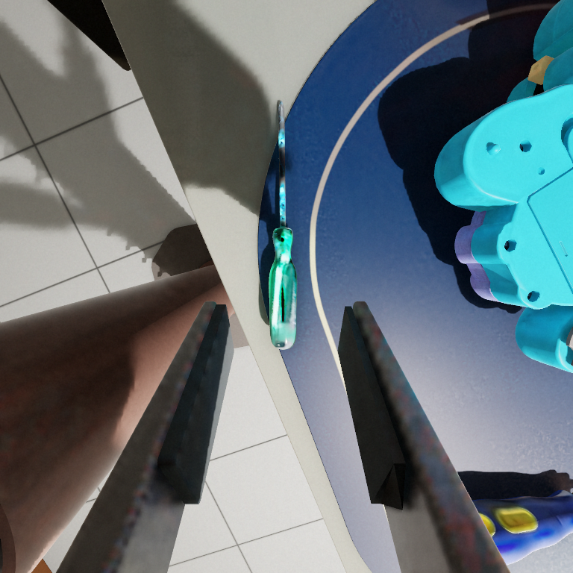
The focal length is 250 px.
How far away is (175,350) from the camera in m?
0.331

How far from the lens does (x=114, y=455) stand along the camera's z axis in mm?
217

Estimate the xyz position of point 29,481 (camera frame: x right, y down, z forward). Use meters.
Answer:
(-0.148, 0.113, 0.143)

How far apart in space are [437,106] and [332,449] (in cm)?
21.0

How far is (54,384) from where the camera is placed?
6.98 inches

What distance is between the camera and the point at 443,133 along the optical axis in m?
0.131

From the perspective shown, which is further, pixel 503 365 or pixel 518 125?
pixel 503 365

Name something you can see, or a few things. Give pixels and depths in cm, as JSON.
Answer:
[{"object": "blue toy elephant piano", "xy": [526, 151], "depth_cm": 9.6}, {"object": "green screwdriver", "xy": [282, 265], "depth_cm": 13.0}]

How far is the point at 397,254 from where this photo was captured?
14.2 cm

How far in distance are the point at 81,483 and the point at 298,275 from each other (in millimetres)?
216

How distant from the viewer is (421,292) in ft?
0.478

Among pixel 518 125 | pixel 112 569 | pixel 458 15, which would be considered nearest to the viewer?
pixel 112 569

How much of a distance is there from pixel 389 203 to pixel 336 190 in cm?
3.0

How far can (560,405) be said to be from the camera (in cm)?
15.8

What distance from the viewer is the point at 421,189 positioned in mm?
136

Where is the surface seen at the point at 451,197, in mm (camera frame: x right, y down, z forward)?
(72, -39, 108)

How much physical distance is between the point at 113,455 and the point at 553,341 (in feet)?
1.018
